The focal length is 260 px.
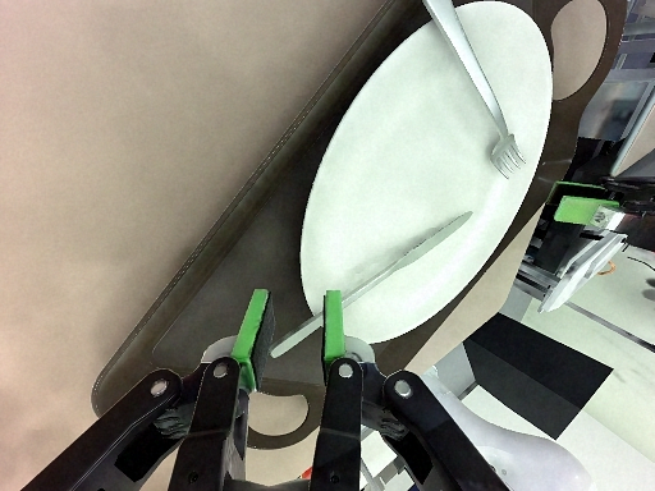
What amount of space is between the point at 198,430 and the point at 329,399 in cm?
3.8

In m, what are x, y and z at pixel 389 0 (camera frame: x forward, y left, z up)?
(0.105, -0.025, 0.100)

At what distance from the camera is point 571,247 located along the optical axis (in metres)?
1.126

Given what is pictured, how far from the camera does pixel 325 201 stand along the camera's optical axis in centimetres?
14.4

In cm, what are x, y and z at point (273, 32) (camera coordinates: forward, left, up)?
(11.2, 2.4, 9.3)

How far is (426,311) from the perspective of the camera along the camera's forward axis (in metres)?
0.281

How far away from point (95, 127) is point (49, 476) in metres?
0.109

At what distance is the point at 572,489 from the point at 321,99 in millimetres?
688

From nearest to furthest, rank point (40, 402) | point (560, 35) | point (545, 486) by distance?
point (40, 402) → point (560, 35) → point (545, 486)

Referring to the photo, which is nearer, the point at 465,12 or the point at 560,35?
the point at 465,12

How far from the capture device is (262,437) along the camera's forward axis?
199 millimetres

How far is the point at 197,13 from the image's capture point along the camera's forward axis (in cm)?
9.7

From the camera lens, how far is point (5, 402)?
0.409 feet

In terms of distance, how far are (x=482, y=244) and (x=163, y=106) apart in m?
0.305

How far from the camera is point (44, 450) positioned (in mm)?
147

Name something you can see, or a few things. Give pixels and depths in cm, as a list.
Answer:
- silver fork [470, 62]: 13.6 cm

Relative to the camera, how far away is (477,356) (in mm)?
1020

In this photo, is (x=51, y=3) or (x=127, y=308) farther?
(x=127, y=308)
